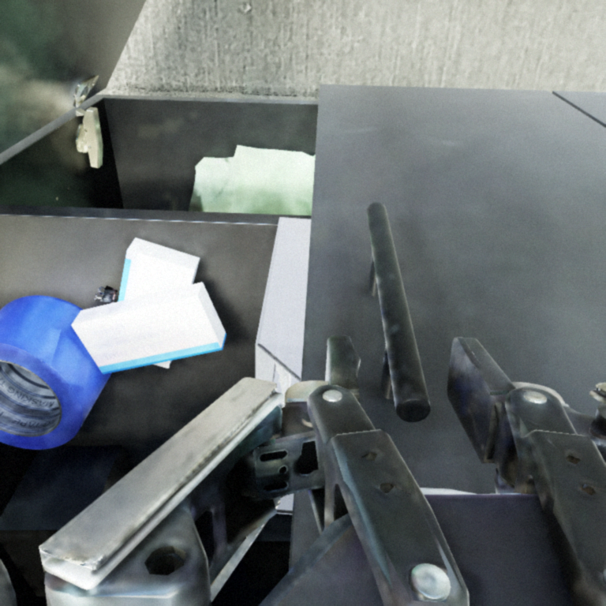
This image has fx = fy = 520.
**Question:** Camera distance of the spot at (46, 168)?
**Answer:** 22.5 in

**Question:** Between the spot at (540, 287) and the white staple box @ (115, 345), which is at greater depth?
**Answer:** the white staple box @ (115, 345)

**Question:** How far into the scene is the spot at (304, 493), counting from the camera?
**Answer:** 6.9 in

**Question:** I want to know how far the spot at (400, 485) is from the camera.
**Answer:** 3.4 in

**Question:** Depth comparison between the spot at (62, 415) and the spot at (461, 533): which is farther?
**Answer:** the spot at (62, 415)

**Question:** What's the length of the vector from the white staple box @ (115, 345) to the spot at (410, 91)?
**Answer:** 19.7 in

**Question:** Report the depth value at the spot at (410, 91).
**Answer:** 26.8 in

